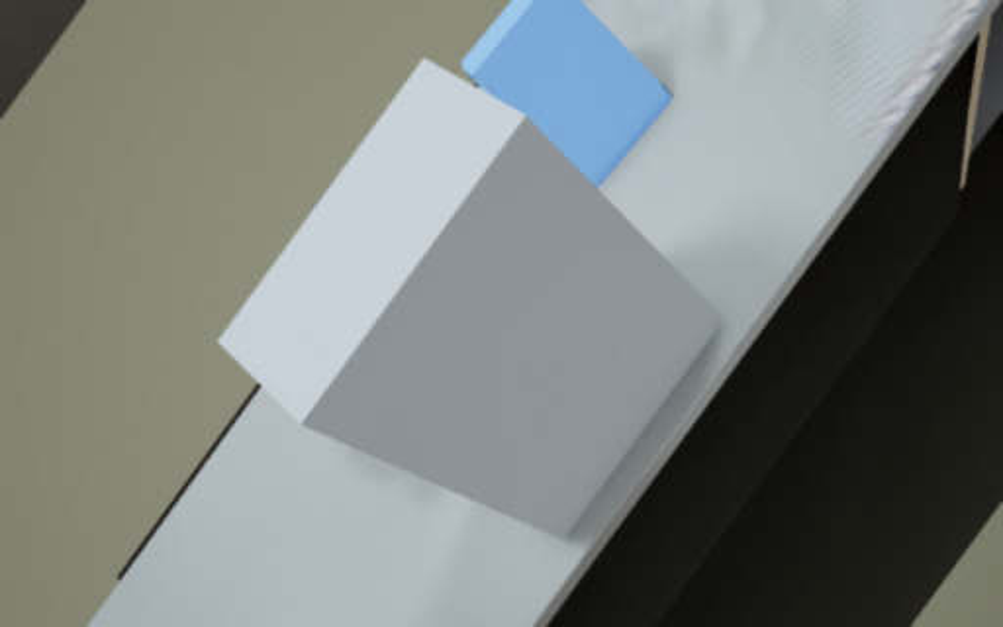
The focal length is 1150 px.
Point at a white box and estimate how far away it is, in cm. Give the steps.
Position in the image: (428, 269)
Edge pixels: (377, 458), (583, 175)
Span in the image = sqrt((583 - 377)**2 + (458 - 175)**2) = 350 px
Physical span ~ 20.0 cm
Depth = focal length * physical span / span in the image = 1150 * 20.0 / 350 = 65.7 cm
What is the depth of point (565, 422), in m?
0.768
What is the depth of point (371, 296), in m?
0.612
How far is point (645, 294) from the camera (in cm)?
75.8
